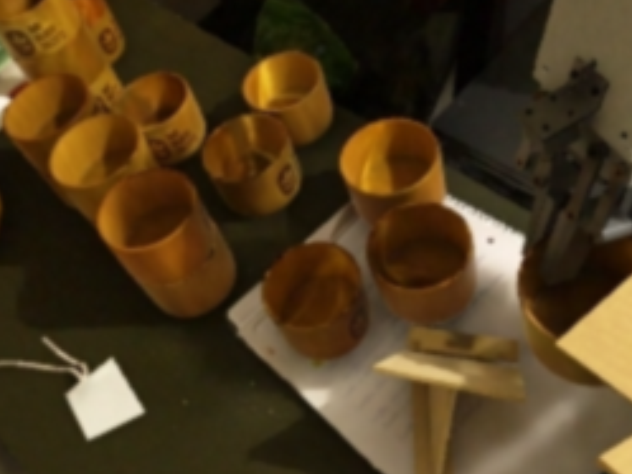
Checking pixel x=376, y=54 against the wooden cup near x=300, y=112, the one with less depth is the wooden cup near x=300, y=112.
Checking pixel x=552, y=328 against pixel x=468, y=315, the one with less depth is pixel x=552, y=328.
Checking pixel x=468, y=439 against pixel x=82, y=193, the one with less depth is pixel x=468, y=439.
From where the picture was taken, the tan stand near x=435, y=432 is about 61.1 centimetres away.
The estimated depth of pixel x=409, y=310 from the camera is 65.7 centimetres.
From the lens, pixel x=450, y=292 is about 63.8 centimetres away.
